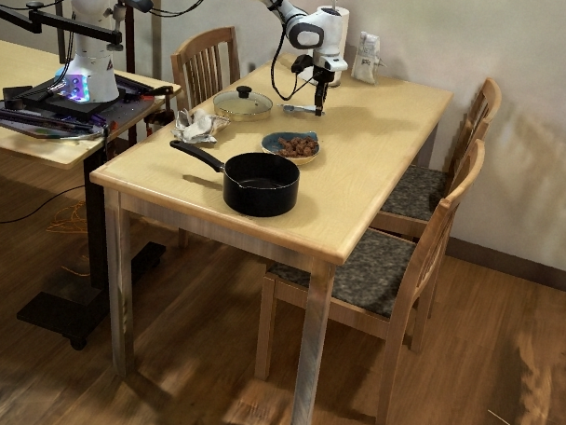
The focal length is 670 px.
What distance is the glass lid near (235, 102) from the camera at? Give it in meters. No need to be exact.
roughly 2.3 metres

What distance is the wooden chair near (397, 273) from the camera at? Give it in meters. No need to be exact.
roughly 2.2 metres

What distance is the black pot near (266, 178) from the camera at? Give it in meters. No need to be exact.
roughly 1.9 metres

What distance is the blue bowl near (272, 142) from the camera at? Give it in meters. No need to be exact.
roughly 2.1 metres

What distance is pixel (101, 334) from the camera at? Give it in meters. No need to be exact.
roughly 2.4 metres

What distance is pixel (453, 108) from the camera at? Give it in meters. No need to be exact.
roughly 2.7 metres

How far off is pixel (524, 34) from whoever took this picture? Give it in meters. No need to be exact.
roughly 2.5 metres

